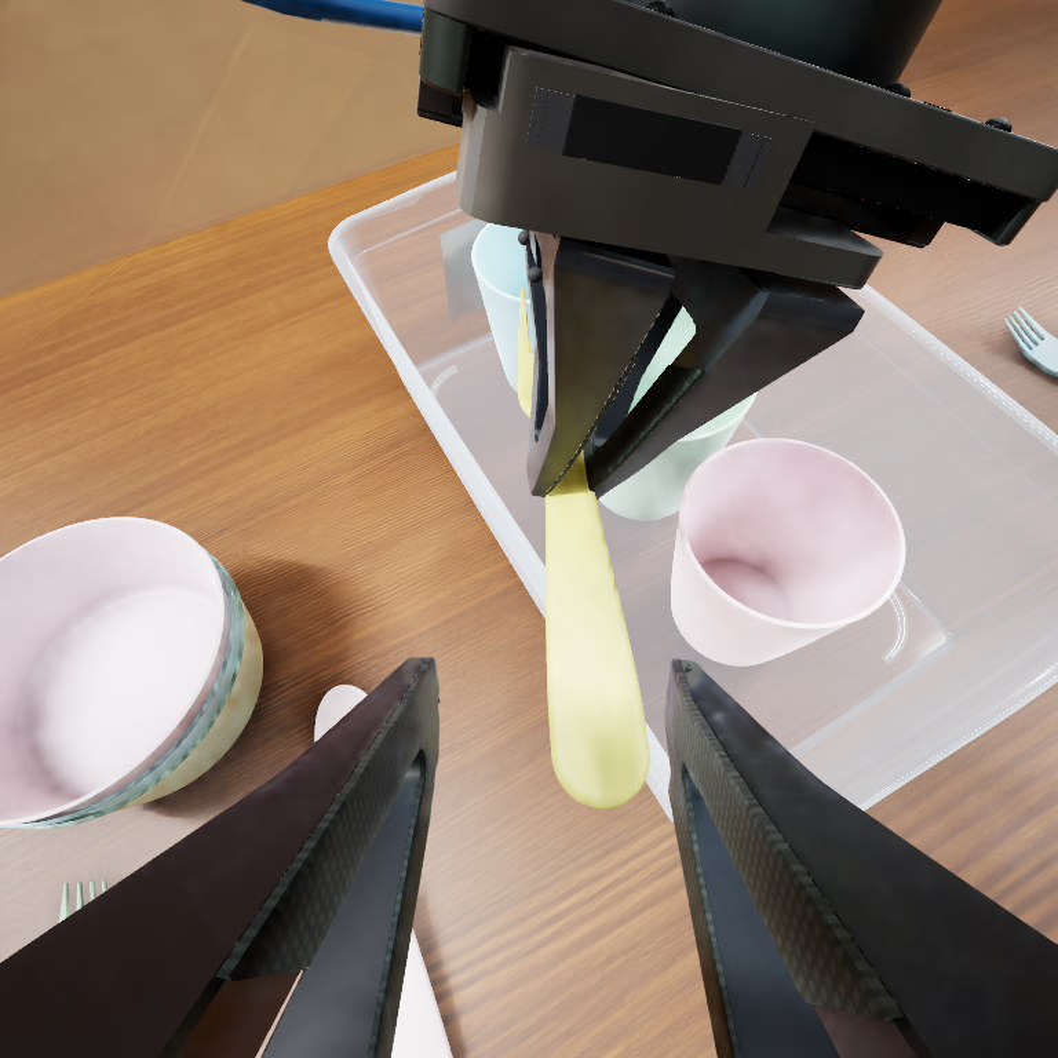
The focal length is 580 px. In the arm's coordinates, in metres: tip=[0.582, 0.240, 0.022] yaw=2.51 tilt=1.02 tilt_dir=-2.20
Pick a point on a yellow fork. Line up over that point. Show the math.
Yellow fork: at (580, 718)
Going straight down, the gripper lands at: (552, 732)
Gap right in the picture ≈ 0.006 m
Gap up in the picture ≈ 0.003 m
Picture right, in the arm's axes = (cos(yaw), sin(yaw)) = (cos(2.51), sin(2.51)) = (-0.807, 0.590)
Picture up, in the arm's axes = (-sin(yaw), cos(yaw)) = (-0.590, -0.807)
Move = gap right × picture right + gap up × picture up = 0.006 × (-0.807, 0.590) + 0.003 × (-0.590, -0.807) = (-0.007, 0.001) m
Goal = tip + move = (0.582, 0.240) + (-0.007, 0.001) = (0.575, 0.241) m
Distance to move = √((-0.007)² + 0.001²) = 0.007 m
Lined up already (within 0.02 m)? 0.007 < 0.02, so yes
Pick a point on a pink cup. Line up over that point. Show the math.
Pink cup: at (816, 566)
Going straight down, the gripper lands at: (552, 732)
Gap right in the picture ≈ 0.113 m
Gap up in the picture ≈ 0.084 m
Picture right, in the arm's axes = (cos(yaw), sin(yaw)) = (cos(2.51), sin(2.51)) = (-0.807, 0.590)
Picture up, in the arm's axes = (-sin(yaw), cos(yaw)) = (-0.590, -0.807)
Move = gap right × picture right + gap up × picture up = 0.113 × (-0.807, 0.590) + 0.084 × (-0.590, -0.807) = (-0.141, -0.001) m
Goal = tip + move = (0.582, 0.240) + (-0.141, -0.001) = (0.441, 0.239) m
Distance to move = √((-0.141)² + (-0.001)²) = 0.141 m
Lined up already (within 0.02 m)? 0.141 ≥ 0.02, so no
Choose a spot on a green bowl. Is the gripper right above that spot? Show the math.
Green bowl: at (211, 752)
Going straight down, the gripper lands at: (552, 732)
Gap right in the picture ≈ -0.141 m
Gap up in the picture ≈ 0.011 m (measured in the arm's xy plane; from this camera angle, the point appears below the landing spot)
Picture right, in the arm's axes = (cos(yaw), sin(yaw)) = (cos(2.51), sin(2.51)) = (-0.807, 0.590)
Picture up, in the arm's axes = (-sin(yaw), cos(yaw)) = (-0.590, -0.807)
Move = gap right × picture right + gap up × picture up = -0.141 × (-0.807, 0.590) + 0.011 × (-0.590, -0.807) = (0.107, -0.092) m
Goal = tip + move = (0.582, 0.240) + (0.107, -0.092) = (0.689, 0.148) m
Distance to move = √(0.107² + (-0.092)²) = 0.141 m
Lined up (within 0.02 m)? 0.141 ≥ 0.02, so no
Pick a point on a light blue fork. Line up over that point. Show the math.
Light blue fork: at (1042, 353)
Going straight down, the gripper lands at: (552, 732)
Gap right in the picture ≈ 0.292 m
Gap up in the picture ≈ 0.235 m
Picture right, in the arm's axes = (cos(yaw), sin(yaw)) = (cos(2.51), sin(2.51)) = (-0.807, 0.590)
Picture up, in the arm's axes = (-sin(yaw), cos(yaw)) = (-0.590, -0.807)
Move = gap right × picture right + gap up × picture up = 0.292 × (-0.807, 0.590) + 0.235 × (-0.590, -0.807) = (-0.374, -0.017) m
Goal = tip + move = (0.582, 0.240) + (-0.374, -0.017) = (0.208, 0.223) m
Distance to move = √((-0.374)² + (-0.017)²) = 0.374 m
Lined up already (within 0.02 m)? 0.374 ≥ 0.02, so no
